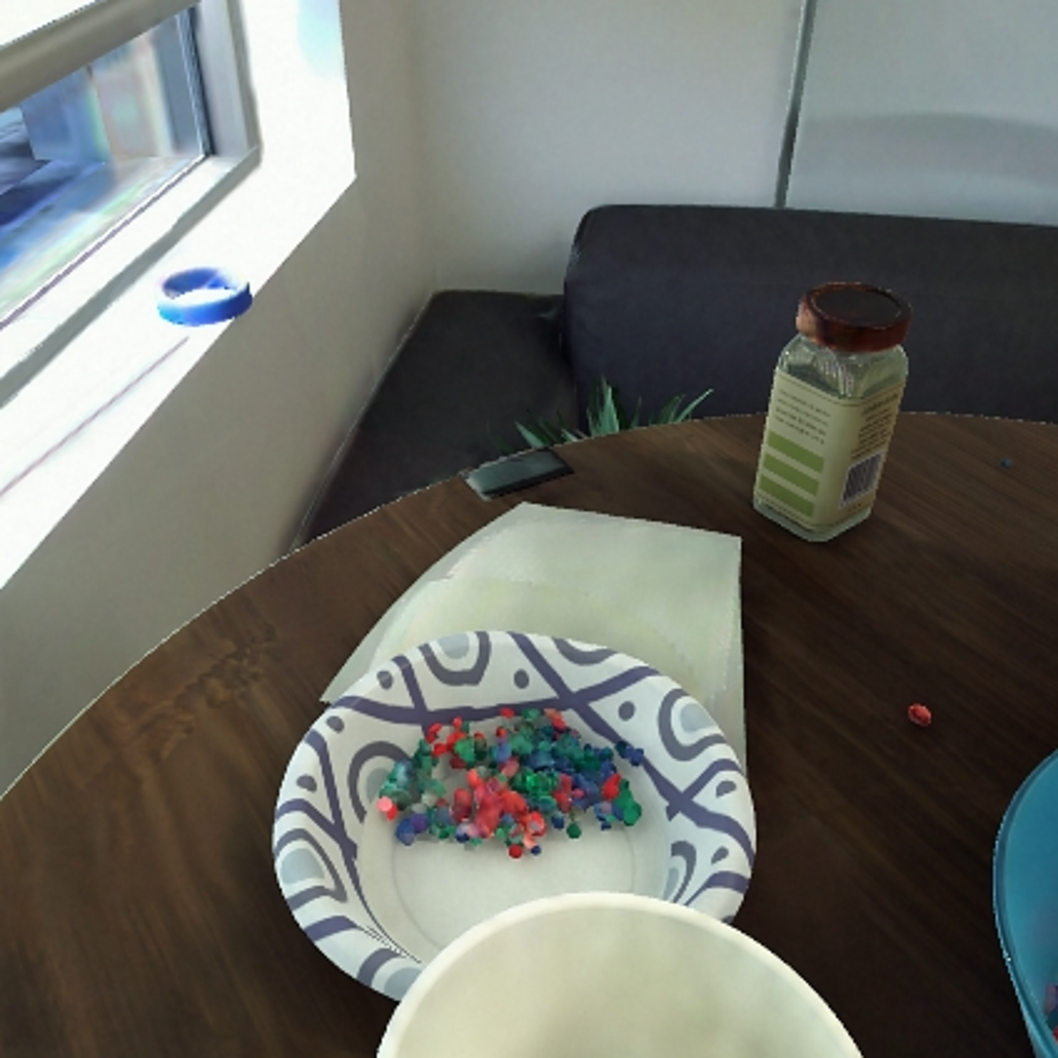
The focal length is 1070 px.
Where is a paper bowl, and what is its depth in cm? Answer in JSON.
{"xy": [684, 794], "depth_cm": 35.4}
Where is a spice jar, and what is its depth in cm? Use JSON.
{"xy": [827, 420], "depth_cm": 45.2}
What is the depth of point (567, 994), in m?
0.23
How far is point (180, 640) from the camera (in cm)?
44.6
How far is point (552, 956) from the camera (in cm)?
22.3
